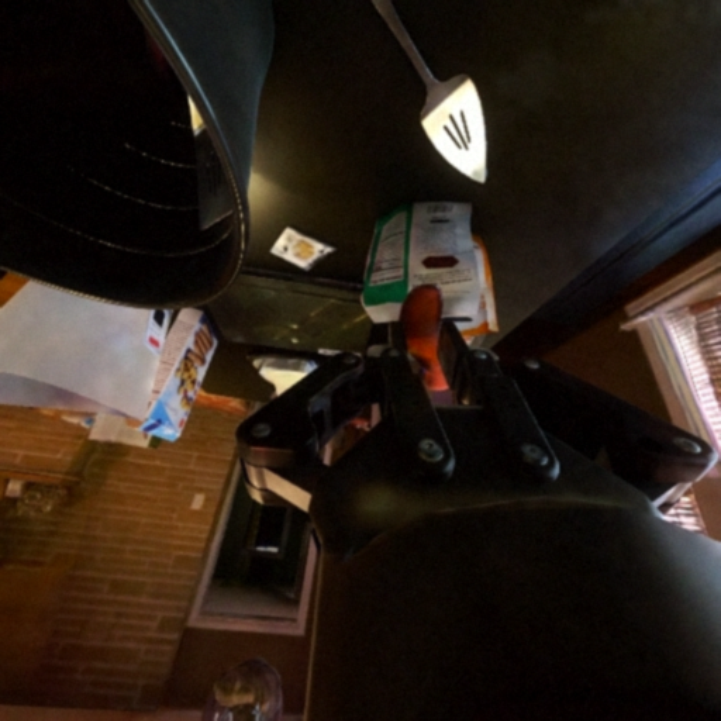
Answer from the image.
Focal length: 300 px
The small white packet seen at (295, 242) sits 53.2 centimetres from the camera.
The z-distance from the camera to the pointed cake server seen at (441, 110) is 33.7 centimetres.
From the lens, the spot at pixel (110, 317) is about 43.3 centimetres away.
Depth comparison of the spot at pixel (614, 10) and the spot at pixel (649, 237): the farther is the spot at pixel (649, 237).
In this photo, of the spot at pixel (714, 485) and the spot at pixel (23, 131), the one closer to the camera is the spot at pixel (23, 131).
